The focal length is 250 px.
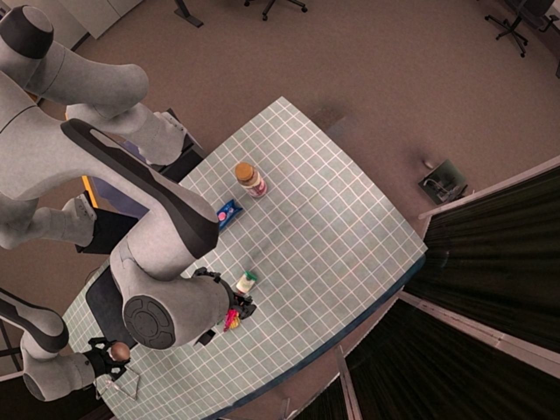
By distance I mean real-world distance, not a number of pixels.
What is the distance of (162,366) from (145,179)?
758mm

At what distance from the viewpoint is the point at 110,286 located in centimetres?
75.0

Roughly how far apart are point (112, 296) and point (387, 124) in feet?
5.802

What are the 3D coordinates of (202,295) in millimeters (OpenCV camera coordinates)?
(-105, 115, 316)

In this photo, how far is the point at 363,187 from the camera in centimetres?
70.1

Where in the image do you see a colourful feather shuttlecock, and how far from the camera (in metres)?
[244, 288], 0.658 metres

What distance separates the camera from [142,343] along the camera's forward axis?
0.234 metres

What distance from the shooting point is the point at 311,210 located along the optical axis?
0.709 meters

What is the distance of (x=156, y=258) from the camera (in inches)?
11.10

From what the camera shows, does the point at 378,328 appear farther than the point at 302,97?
No

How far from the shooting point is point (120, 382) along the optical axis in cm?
68.2

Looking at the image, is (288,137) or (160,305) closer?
(160,305)

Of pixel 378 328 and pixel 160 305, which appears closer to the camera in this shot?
pixel 160 305

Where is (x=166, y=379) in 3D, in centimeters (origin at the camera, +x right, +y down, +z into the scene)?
(-39.7, 59.2, 66.9)

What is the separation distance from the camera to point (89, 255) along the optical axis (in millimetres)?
1619

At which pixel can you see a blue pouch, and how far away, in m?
(227, 216), 0.703 m

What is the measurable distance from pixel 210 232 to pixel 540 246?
677 mm

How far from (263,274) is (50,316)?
565mm

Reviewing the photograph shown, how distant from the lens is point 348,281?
66.2 cm
